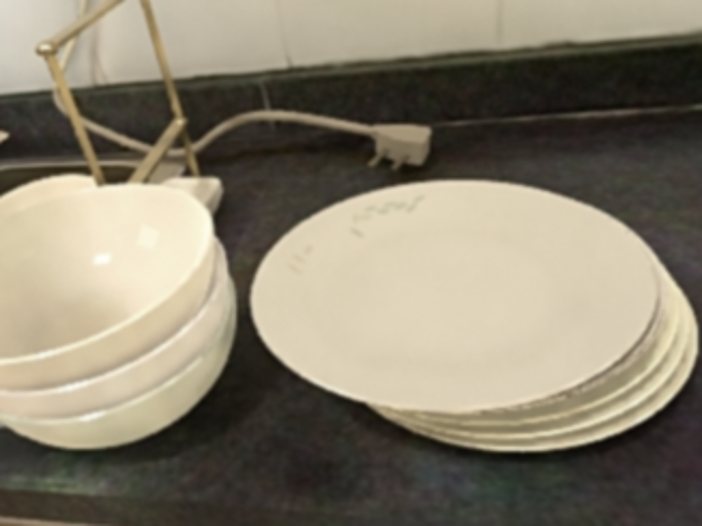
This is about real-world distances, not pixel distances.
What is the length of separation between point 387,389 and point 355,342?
48 mm

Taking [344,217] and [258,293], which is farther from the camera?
[344,217]

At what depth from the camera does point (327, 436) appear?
335mm

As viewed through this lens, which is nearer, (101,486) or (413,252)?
(101,486)

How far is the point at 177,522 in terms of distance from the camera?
32.2cm

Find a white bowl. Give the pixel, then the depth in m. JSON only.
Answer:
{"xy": [106, 389], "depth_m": 0.279}

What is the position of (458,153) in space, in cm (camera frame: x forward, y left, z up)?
(58.3, -9.1, 9.3)

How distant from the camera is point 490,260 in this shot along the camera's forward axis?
0.363 metres

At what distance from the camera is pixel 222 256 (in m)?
0.343

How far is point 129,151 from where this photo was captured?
0.683 meters

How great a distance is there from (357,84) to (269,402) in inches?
14.60

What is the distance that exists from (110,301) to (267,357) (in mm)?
99

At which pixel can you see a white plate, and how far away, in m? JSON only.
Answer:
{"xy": [411, 269], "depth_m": 0.364}

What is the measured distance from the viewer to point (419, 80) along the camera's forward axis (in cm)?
62.1

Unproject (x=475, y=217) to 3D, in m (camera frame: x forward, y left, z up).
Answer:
(0.395, -0.072, 0.025)

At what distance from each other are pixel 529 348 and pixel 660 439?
0.083 m

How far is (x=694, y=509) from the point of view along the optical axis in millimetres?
281

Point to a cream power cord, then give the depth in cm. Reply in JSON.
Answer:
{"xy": [398, 142], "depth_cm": 54.8}

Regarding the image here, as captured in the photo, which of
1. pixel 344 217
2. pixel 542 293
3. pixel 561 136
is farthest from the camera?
pixel 561 136

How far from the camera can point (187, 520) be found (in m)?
0.319
